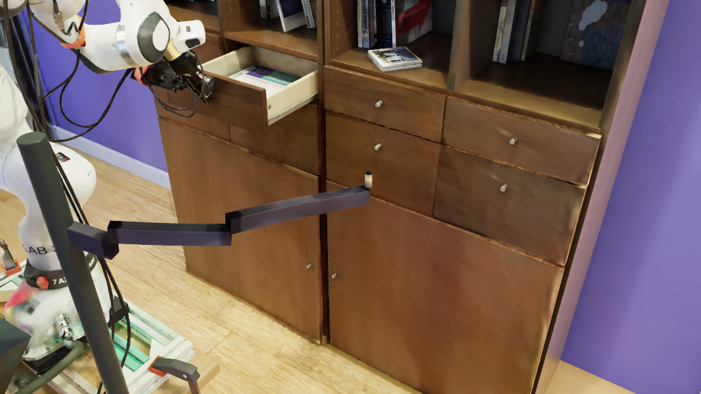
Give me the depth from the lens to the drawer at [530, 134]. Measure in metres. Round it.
1.3
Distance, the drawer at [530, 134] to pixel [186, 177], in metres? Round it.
1.3
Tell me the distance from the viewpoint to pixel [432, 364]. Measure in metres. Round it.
1.8
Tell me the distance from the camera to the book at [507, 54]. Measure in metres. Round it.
1.5
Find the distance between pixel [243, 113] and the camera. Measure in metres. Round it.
1.5
